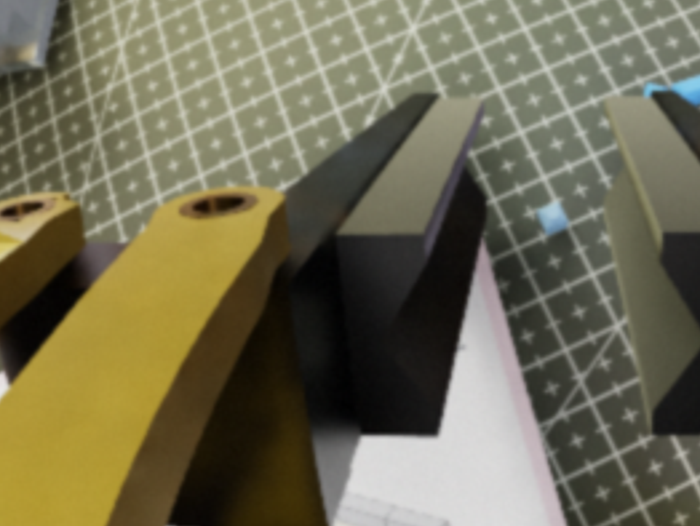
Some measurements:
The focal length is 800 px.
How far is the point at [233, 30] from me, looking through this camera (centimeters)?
16.5 cm.

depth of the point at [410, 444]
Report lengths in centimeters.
13.3 cm.

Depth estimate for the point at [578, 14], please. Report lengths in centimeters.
14.7 cm.

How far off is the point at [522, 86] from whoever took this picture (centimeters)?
14.6 cm.

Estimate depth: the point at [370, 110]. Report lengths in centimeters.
15.2 cm.

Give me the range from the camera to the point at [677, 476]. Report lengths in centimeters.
12.3 cm.

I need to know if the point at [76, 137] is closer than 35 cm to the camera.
Yes.

